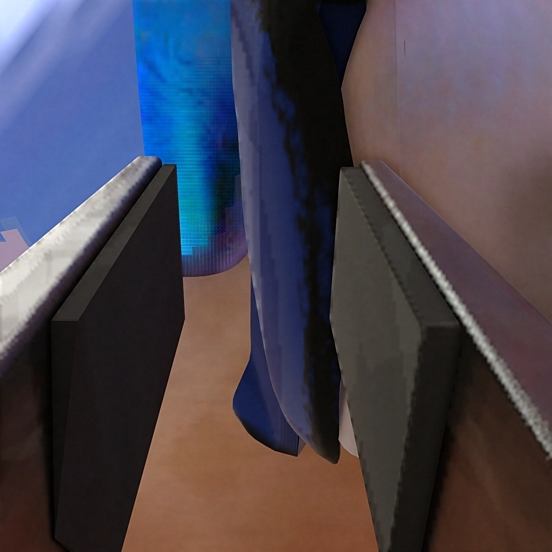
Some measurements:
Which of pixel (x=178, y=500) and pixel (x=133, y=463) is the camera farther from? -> pixel (x=178, y=500)
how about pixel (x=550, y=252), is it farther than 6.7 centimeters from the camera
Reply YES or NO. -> YES
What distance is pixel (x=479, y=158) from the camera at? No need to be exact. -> 10 centimeters
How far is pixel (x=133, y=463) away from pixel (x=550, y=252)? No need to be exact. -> 8 centimeters
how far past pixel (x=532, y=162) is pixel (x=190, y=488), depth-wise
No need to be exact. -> 28 centimeters
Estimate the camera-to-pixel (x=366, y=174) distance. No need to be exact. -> 8 centimeters
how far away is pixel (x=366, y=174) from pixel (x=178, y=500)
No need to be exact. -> 36 centimeters
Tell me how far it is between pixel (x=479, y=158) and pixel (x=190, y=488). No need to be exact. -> 35 centimeters
